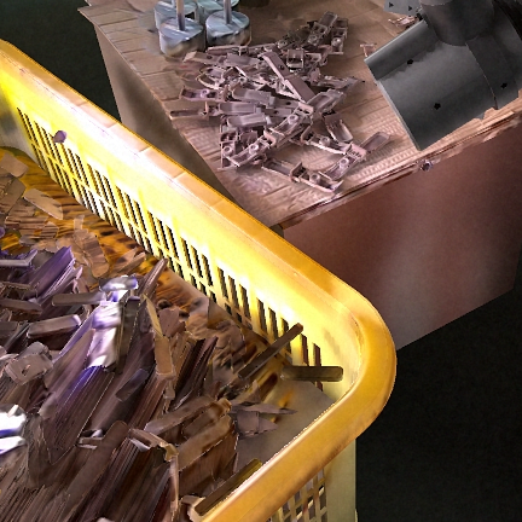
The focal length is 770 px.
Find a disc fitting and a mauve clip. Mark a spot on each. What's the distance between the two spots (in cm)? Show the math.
Disc fitting: pixel (172, 42), depth ~ 100.4 cm
Mauve clip: pixel (303, 110), depth ~ 89.8 cm
Gap in the image plane ~ 20.6 cm
Depth gap = 100.4 - 89.8 = 10.6 cm
Distance = sqrt(gap in the image plane**2 + depth gap**2) = sqrt(20.6**2 + 10.6**2) = 23.2 cm
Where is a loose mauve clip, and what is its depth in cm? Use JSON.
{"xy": [272, 164], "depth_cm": 86.4}
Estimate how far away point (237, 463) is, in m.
0.81
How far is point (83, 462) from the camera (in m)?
0.64
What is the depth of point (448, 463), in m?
0.97
